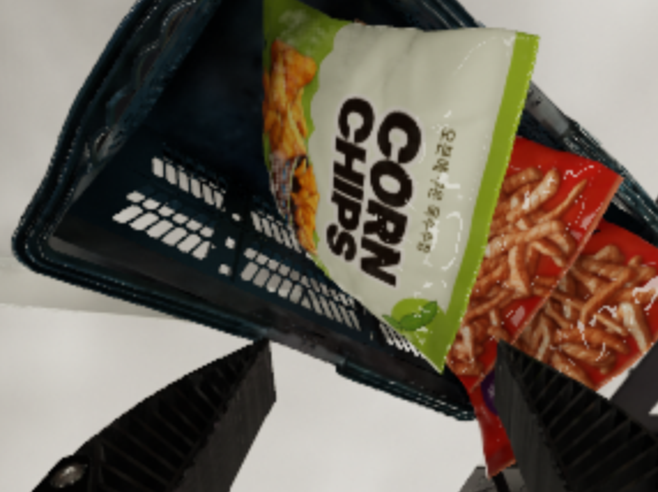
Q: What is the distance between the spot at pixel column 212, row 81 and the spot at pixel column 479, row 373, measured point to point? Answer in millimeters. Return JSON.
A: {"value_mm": 279}
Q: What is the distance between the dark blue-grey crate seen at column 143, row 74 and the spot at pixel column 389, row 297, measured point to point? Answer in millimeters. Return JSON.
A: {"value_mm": 151}
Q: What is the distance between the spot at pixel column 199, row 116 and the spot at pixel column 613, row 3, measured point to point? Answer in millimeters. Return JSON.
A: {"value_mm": 345}
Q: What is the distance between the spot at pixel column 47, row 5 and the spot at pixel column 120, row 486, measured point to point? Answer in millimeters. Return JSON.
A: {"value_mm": 316}
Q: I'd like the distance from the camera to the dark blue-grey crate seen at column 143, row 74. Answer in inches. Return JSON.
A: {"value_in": 7.2}
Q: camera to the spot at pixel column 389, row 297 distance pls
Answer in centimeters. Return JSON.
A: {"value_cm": 23.3}
